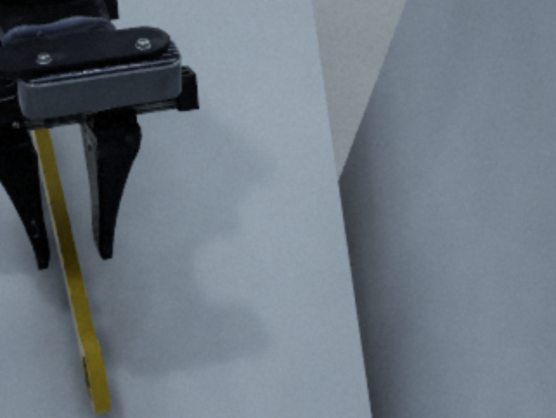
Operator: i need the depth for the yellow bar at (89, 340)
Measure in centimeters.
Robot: Roughly 66.3 cm.
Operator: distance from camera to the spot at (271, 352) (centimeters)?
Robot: Estimated at 70.3 cm.
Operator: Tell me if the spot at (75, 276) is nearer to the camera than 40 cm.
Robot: no
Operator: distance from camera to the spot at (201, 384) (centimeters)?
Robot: 68.8 cm or so.
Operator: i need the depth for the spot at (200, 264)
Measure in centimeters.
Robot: Somewhere near 72.3 cm.
